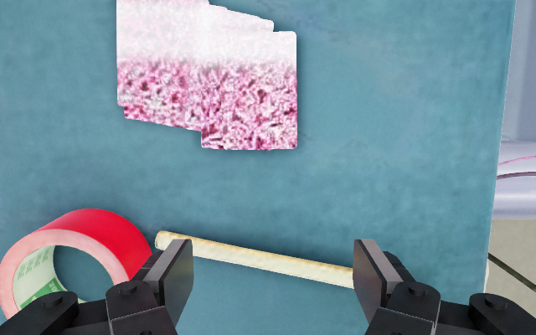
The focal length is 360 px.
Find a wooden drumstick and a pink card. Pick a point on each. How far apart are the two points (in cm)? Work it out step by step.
Wooden drumstick: at (301, 270), depth ≈ 29.2 cm
Pink card: at (247, 110), depth ≈ 27.3 cm
Offset in the image plane ≈ 13.4 cm
Depth offset = 29.2 − 27.3 = 1.9 cm
Straight-line distance = √(offset in the image plane² + depth offset²) = √(13.4² + 1.9²) = 13.5 cm
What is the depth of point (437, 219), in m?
0.299
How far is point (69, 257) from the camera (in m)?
0.312
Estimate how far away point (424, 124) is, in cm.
28.4
